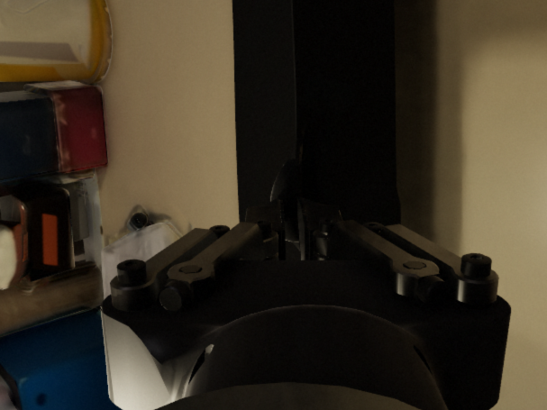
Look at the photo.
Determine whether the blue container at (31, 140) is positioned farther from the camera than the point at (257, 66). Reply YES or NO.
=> YES
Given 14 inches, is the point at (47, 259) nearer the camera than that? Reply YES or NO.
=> NO
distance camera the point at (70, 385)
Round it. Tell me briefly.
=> The distance between the lens and the point at (70, 385) is 62 centimeters.
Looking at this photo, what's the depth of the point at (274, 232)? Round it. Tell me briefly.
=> In this image, the depth of the point at (274, 232) is roughly 18 centimeters.
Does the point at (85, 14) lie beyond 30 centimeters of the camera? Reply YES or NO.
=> YES
